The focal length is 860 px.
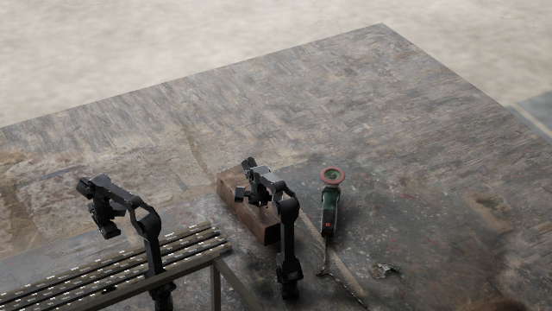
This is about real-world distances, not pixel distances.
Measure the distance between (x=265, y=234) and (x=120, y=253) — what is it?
0.558m

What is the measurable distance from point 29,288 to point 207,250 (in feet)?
2.188

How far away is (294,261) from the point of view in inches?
121.08

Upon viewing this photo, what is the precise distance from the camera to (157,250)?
2.942 meters

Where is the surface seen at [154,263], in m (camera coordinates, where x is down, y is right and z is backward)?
(0.370, -0.417, -2.955)

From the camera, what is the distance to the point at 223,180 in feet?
11.487

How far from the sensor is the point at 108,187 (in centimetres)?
293.6

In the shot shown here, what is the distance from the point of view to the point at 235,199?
329.5cm

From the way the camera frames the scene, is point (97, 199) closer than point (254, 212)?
Yes

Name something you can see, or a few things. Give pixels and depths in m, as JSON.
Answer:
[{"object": "metal bar", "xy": [102, 272], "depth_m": 3.197}, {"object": "green angle grinder", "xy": [330, 197], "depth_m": 3.477}, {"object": "dirty grey rag", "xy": [376, 269], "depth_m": 3.268}]

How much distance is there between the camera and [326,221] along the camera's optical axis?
337.7 centimetres

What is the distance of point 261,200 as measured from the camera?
10.754 feet

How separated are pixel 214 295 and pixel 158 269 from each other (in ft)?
3.109

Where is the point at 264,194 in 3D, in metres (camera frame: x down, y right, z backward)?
(0.150, -0.044, -3.270)

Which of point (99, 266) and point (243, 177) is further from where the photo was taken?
point (243, 177)

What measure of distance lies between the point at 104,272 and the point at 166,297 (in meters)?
0.311

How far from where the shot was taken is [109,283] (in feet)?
10.410

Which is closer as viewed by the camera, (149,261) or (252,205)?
(149,261)
